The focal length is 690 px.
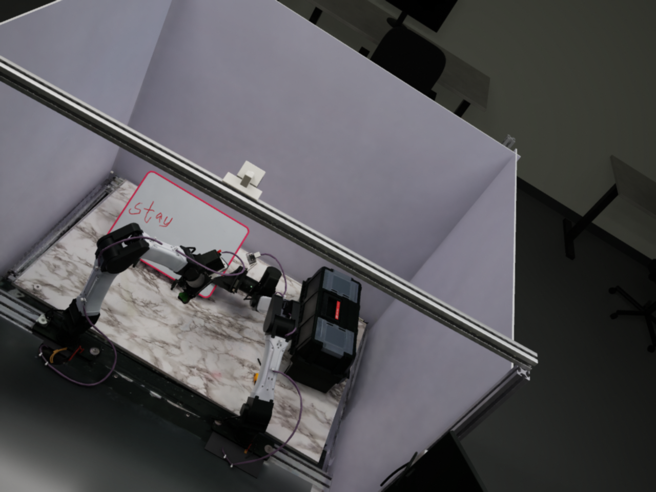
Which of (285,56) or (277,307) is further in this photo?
(285,56)

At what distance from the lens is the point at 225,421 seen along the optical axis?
2120 mm

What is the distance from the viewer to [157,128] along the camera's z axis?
255.0 centimetres

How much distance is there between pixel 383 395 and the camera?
2147mm

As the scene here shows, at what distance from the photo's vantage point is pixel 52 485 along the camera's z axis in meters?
1.754

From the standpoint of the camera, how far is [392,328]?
2.509 m

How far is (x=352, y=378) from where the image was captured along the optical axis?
2588mm

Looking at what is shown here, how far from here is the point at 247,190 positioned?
4.251ft

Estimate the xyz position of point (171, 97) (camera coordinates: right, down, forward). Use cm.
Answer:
(-56.0, -53.1, 246.9)

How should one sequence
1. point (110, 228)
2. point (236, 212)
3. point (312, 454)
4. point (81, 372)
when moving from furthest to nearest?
point (236, 212) > point (110, 228) > point (312, 454) > point (81, 372)

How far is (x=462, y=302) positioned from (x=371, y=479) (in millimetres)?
544

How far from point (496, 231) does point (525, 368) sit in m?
0.692

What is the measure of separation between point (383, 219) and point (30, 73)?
1494 mm

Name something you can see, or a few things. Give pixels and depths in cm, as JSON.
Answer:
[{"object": "black toolbox", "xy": [322, 328], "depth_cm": 231.9}]

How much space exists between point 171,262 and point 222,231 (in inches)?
18.51

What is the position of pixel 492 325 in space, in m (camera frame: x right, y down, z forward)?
(0.393, 0.189, 1.647)

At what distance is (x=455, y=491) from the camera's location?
1.383 meters

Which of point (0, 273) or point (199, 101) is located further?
point (199, 101)
